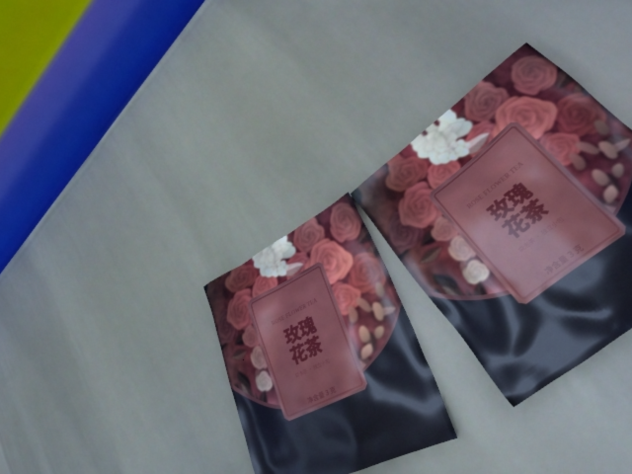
Q1. What's the z-distance of the black packet at x=320, y=393 from the camera?
a. 8.1 cm b. 37.0 cm c. 17.3 cm
A1. c

Q2. Please report how much more distance separates the camera from the spot at pixel x=335, y=410 than from the spot at pixel x=575, y=254.
a. 3.0 cm b. 1.8 cm
A2. a

Q3. How far apart, point to point, are the black packet at x=320, y=393 and the spot at pixel x=191, y=433?
a. 4.8 cm b. 7.1 cm
A3. b

Q4. What's the 3D distance the spot at pixel x=71, y=419 to the spot at pixel x=518, y=163?
a. 24.2 cm b. 14.9 cm
A4. a

Q5. Please report the distance between the lens and the spot at pixel x=442, y=206.
a. 16.1 cm b. 8.7 cm c. 29.8 cm d. 55.0 cm
A5. a

Q6. please estimate depth for the spot at pixel x=191, y=433
a. 36.6 cm b. 65.3 cm c. 116.4 cm d. 20.6 cm
A6. d

Q7. How far is the spot at pixel x=71, y=419 beyond the spot at pixel x=518, y=163 as seen from the camera?
a. 5.1 cm b. 9.3 cm
A7. b

Q8. Determine whether the spot at pixel x=30, y=336 is located at a distance greater than 60 cm from the camera.
a. No b. Yes
A8. a

